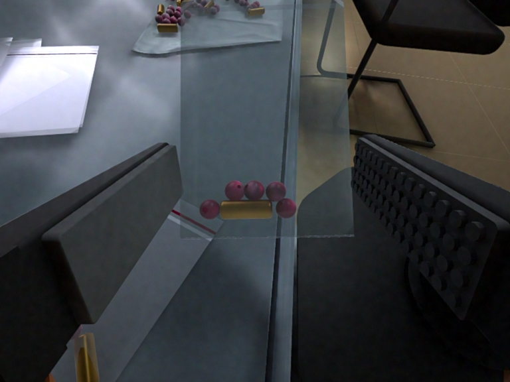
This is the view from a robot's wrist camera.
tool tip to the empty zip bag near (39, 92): 19.2 cm
